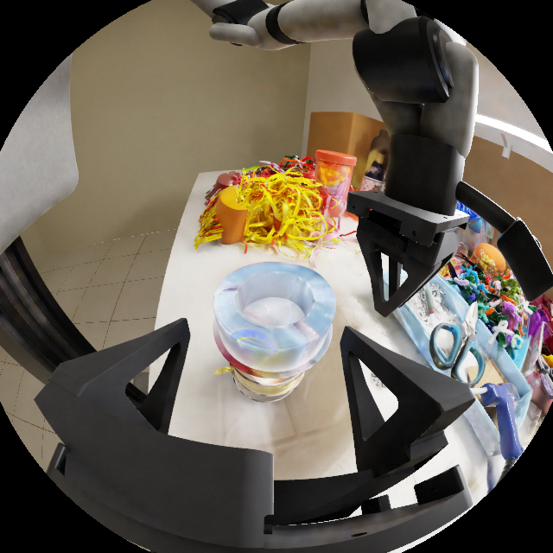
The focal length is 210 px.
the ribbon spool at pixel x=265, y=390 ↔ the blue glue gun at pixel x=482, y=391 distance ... 10 inches
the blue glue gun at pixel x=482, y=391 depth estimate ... 5 inches
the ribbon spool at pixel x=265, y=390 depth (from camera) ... 6 inches
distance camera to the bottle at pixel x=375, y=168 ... 24 inches
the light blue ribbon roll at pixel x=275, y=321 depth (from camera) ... 6 inches
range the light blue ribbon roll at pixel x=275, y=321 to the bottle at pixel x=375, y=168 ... 28 inches
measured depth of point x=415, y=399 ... 2 inches
